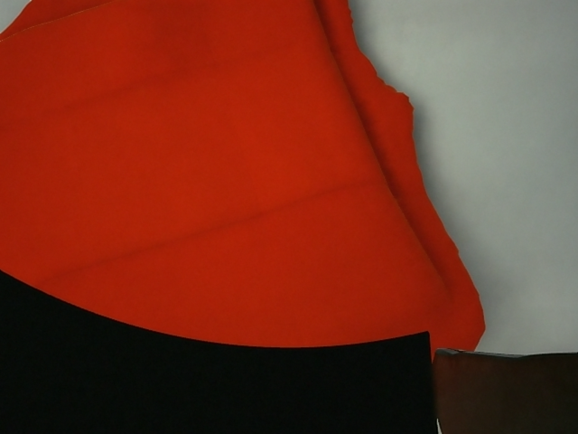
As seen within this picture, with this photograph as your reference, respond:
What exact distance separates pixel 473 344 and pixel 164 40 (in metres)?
0.21

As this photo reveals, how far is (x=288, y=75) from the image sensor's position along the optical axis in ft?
1.00

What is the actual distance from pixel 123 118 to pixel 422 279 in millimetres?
169

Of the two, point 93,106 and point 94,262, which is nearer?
point 94,262

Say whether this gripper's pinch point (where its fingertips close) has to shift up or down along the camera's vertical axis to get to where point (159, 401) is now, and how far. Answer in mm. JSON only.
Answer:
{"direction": "up", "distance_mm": 19}

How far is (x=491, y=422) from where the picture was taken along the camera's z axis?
9.3 cm

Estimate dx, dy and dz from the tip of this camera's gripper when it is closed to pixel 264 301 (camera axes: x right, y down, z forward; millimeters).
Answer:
(-11, 9, 115)

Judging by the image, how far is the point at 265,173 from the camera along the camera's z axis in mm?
283

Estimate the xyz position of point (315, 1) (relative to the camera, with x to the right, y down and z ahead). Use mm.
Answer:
(15, -123, 336)

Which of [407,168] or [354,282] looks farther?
[407,168]

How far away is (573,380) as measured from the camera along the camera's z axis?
0.07 meters

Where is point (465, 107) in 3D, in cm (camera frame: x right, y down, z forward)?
(10.4, -6.5, 34.5)

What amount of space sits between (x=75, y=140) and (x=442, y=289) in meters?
0.19

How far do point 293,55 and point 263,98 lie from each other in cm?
3.0

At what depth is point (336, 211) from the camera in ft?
0.87

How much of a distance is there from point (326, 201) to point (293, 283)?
0.157 ft

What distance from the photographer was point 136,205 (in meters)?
0.28

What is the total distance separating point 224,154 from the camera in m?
0.29

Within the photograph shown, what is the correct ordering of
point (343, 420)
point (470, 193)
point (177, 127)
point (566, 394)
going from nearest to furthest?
point (343, 420), point (566, 394), point (177, 127), point (470, 193)

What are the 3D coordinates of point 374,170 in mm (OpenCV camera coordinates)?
(41, -22, 283)

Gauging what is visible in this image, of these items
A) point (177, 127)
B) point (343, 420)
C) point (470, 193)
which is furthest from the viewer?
point (470, 193)

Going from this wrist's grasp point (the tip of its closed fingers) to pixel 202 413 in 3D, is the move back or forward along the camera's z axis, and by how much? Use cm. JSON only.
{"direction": "back", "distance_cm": 10.5}

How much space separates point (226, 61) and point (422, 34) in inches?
5.13

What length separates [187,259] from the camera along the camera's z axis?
0.861 feet

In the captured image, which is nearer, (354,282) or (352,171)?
(354,282)

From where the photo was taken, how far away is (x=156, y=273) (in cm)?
25.9

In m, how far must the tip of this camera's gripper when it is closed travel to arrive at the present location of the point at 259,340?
0.11
